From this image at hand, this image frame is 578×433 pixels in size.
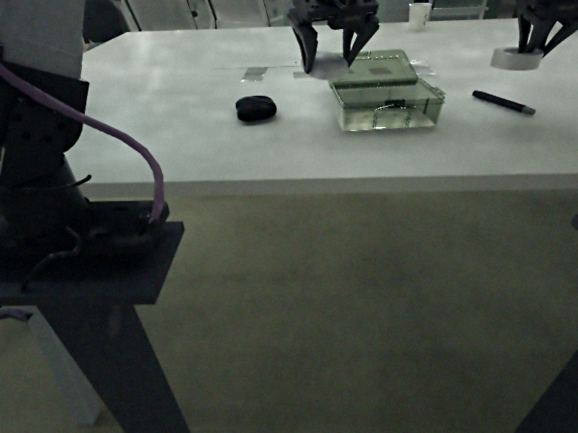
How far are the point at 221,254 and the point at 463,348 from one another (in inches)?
36.56

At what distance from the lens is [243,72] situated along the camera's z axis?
0.905 m

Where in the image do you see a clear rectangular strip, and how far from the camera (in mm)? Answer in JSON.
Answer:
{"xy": [258, 73], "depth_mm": 873}

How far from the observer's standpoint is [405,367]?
1.047m

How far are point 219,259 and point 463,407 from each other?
3.135 ft

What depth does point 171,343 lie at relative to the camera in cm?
113.8

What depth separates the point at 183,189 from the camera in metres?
0.486

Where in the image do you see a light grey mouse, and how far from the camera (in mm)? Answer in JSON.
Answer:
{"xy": [330, 60], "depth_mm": 529}

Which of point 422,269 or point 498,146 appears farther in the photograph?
point 422,269

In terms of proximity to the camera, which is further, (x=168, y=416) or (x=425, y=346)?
(x=425, y=346)

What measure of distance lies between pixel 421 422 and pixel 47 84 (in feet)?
3.455

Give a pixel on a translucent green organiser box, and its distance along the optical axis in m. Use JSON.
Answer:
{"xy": [391, 80], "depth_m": 0.642}

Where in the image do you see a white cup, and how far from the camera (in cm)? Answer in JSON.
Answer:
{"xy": [419, 10], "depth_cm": 120.8}

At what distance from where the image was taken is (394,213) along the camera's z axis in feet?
5.434

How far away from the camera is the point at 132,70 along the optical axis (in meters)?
0.963

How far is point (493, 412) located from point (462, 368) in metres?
0.127

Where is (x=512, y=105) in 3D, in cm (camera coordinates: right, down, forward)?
(39.6, -19.6, 63.0)

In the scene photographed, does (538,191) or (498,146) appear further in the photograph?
(538,191)

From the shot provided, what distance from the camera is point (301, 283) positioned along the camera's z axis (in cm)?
132.7

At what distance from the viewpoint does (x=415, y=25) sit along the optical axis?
1.241 m

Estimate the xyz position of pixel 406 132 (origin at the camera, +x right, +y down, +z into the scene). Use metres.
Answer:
(0.191, -0.136, 0.578)

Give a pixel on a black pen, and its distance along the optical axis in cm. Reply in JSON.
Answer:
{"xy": [504, 104], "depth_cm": 64.3}
